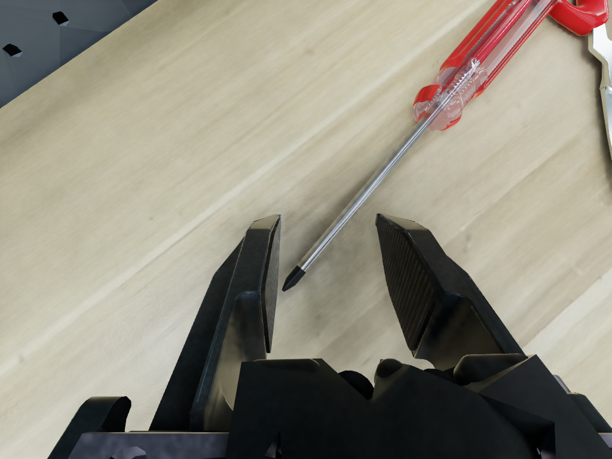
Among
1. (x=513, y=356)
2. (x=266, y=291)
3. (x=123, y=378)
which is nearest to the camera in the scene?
(x=513, y=356)

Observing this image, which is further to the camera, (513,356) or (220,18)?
(220,18)

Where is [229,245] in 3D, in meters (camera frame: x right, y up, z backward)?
(-0.036, -0.008, -0.121)

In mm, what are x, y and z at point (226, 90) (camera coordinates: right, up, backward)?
(-39, 68, -127)

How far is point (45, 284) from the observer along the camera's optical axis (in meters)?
0.12

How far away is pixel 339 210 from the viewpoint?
123 mm

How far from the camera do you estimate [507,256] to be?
0.12 meters

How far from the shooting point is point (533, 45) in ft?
0.43

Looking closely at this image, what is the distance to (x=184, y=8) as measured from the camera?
0.13 meters

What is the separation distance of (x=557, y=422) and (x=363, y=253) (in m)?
0.10

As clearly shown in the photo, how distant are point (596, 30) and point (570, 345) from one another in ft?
0.50

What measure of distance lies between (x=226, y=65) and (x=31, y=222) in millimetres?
118

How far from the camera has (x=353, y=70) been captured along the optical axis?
129 millimetres

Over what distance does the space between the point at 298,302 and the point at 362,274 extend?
33mm

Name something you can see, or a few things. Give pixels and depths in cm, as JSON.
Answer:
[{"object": "red screwdriver", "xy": [482, 43], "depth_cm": 10.7}]

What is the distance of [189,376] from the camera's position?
1.88 inches

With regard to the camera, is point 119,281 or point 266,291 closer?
point 266,291

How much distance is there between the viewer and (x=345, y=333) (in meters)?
0.12
